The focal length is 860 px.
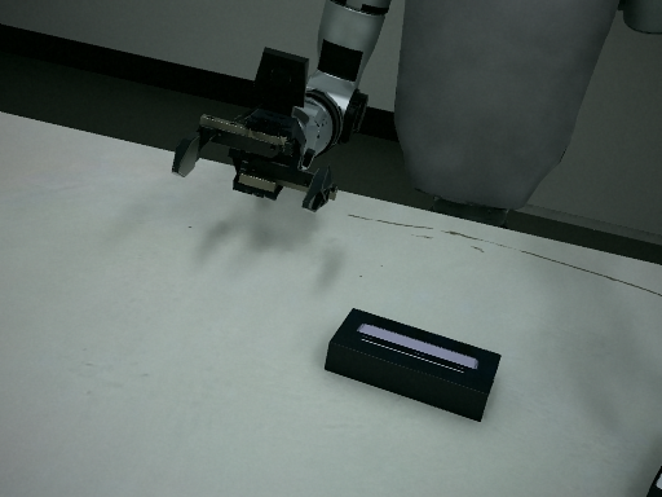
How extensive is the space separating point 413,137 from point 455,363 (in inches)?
15.20

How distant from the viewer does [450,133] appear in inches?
35.28

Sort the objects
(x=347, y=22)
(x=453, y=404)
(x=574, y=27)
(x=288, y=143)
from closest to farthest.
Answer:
(x=453, y=404)
(x=288, y=143)
(x=574, y=27)
(x=347, y=22)

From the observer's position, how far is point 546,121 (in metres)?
0.871

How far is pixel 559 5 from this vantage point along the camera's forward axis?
81.4 cm

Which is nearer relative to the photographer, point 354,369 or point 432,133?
point 354,369

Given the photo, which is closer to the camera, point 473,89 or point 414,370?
point 414,370

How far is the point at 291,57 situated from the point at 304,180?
9.6cm

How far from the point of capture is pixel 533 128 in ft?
2.873

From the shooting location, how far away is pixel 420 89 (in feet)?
2.907

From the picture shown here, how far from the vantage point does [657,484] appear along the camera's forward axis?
1.658 ft

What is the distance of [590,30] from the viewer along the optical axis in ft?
2.710

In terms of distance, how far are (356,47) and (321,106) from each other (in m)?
0.106

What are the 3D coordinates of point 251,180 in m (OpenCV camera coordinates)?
(-0.063, -0.054, 0.678)

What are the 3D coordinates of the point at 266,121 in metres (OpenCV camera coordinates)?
(-0.050, -0.099, 0.666)

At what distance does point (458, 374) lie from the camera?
57.0 cm

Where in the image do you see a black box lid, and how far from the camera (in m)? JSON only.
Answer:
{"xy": [418, 365], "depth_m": 0.572}

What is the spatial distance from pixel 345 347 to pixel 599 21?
45.0 centimetres
